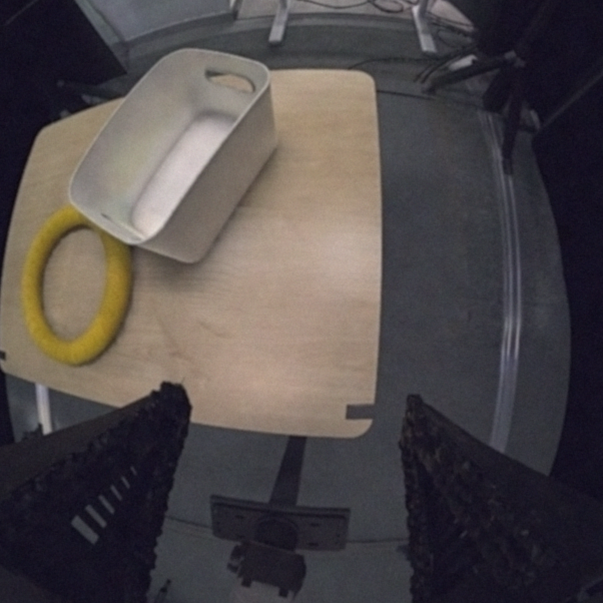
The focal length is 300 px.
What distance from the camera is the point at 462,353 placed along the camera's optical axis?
0.961 metres

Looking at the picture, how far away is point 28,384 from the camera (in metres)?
1.084

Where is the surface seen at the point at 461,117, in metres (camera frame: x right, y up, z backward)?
(0.692, 0.804, -1.023)

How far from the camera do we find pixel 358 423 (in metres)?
0.385

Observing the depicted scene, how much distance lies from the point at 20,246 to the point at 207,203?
0.522 meters

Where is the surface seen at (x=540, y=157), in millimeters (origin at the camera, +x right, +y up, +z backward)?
(1061, 651, -950)

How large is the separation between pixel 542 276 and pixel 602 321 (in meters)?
0.320

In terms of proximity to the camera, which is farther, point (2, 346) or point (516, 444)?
point (516, 444)

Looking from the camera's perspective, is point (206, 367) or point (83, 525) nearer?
point (206, 367)

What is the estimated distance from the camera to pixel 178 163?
43.0 cm

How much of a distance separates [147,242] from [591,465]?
4.845 ft

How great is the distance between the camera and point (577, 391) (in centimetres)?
84.1

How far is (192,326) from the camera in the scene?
0.412 metres

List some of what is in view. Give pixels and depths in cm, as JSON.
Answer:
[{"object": "white plastic basket", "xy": [199, 124], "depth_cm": 43.4}, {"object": "yellow ring", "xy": [47, 235], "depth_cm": 41.1}]

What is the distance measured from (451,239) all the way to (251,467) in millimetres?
1107

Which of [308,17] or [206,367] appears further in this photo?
[308,17]

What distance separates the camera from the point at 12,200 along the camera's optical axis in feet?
3.126

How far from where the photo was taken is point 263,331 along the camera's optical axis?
0.404 metres
